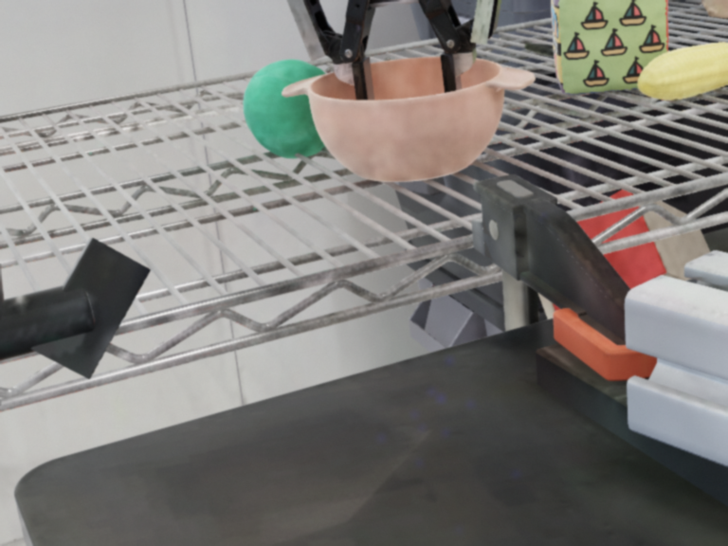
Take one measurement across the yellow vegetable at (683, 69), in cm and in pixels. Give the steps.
True span ≈ 3.5 cm
Edges: (680, 48), (688, 97)
Span in the image = √((688 - 680)² + (97 - 48)²) = 50 px
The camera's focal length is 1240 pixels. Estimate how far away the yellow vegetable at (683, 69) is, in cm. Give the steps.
Depth = focal length · true span / span in the image = 1240 · 3.5 / 50 = 86.8 cm
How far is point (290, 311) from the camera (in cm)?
60.1
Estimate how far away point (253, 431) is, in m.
0.371
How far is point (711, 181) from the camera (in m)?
0.679
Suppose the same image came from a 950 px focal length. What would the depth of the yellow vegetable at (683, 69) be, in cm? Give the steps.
Depth = focal length · true span / span in the image = 950 · 3.5 / 50 = 66.5 cm
